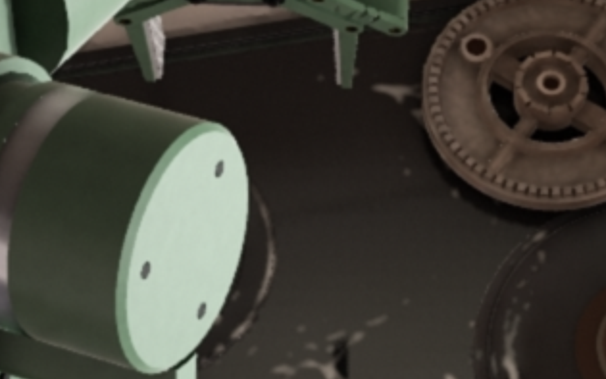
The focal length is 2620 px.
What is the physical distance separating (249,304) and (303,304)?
0.029 metres

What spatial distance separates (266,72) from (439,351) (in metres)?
0.197

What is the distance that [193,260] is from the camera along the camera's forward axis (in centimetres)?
69.9

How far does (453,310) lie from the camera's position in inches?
54.89

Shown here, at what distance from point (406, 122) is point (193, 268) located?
0.759 metres

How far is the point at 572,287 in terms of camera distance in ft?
4.558

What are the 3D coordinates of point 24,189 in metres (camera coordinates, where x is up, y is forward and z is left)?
(0.000, 0.677, 0.072)

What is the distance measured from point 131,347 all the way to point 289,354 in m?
0.705

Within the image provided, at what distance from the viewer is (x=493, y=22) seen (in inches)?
57.88

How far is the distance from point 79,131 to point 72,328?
0.051 meters

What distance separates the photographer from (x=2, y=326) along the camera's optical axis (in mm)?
702

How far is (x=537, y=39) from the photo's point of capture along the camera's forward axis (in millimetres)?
1459

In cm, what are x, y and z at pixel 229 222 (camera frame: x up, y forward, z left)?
(-0.9, 71.4, 2.0)

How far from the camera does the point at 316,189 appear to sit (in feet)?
4.694

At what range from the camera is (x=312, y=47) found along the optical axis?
1.476m

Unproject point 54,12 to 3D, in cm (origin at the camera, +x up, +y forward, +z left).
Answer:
(5.3, 79.3, 7.5)

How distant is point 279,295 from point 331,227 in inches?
1.94

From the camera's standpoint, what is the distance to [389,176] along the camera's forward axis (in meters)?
1.435
